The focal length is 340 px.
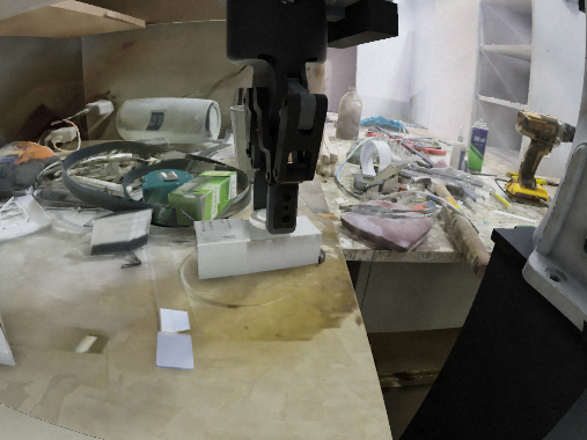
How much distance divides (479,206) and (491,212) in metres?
0.032

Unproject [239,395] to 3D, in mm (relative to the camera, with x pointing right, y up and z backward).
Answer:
(-26, -94, -164)

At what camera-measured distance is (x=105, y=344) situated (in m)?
0.180

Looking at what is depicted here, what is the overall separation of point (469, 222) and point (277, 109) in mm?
426

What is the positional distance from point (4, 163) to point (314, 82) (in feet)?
1.622

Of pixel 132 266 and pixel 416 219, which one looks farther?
pixel 416 219

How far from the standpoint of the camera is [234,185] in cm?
37.9

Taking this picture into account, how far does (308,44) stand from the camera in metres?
0.204

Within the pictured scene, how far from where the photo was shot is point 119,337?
188 millimetres

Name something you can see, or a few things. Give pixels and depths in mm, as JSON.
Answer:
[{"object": "pink cloth", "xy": [402, 229], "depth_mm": 490}, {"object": "small white carton", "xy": [252, 244], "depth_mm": 261}, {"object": "grey cylindrical speaker", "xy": [202, 124], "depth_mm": 585}]

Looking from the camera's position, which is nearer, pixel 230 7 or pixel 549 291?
pixel 549 291

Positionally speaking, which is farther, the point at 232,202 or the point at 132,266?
the point at 232,202

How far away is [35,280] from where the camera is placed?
0.724 feet

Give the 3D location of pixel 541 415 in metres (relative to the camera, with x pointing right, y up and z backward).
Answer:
(0.169, -0.127, -0.161)

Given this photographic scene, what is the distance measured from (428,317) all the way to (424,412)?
0.279 m

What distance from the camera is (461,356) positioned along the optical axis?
27.9 centimetres

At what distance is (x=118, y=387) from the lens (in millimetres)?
154

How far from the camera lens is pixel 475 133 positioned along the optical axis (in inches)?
33.66
